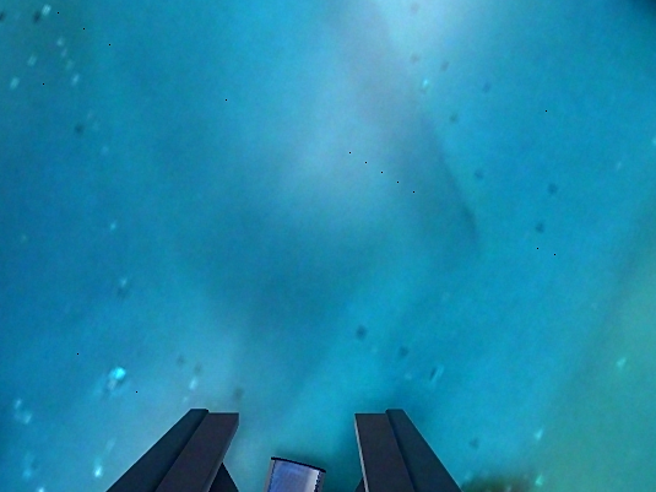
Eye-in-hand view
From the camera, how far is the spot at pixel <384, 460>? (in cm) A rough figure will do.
About 9 cm.
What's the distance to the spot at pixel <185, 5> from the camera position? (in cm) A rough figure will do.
Around 13 cm.
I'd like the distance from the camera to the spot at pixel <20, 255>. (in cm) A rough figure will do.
It's about 13 cm away.
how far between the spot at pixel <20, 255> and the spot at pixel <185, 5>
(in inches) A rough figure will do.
They're about 3 in apart.
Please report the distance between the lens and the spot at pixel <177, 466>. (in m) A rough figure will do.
The camera is 0.09 m from the spot at pixel <177, 466>.
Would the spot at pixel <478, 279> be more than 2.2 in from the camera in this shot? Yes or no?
Yes
